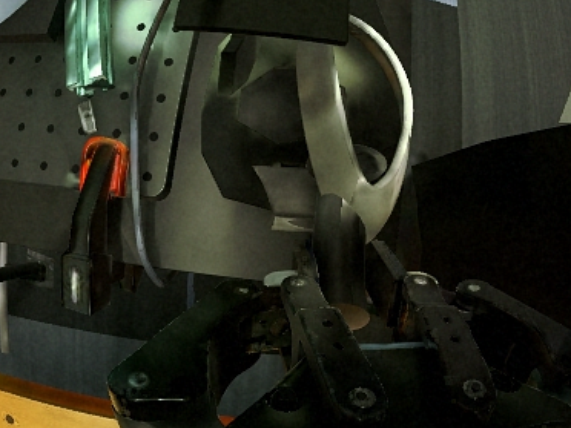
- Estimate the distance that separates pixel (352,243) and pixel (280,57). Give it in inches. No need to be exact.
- Just about 6 inches.
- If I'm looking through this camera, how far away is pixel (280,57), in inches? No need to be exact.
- 10 inches, roughly.
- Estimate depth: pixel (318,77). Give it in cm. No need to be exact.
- Depth: 17 centimeters.
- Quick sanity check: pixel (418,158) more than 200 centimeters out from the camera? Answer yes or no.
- no
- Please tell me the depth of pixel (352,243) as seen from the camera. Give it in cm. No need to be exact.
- Depth: 16 centimeters.
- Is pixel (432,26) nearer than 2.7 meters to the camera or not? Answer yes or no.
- yes
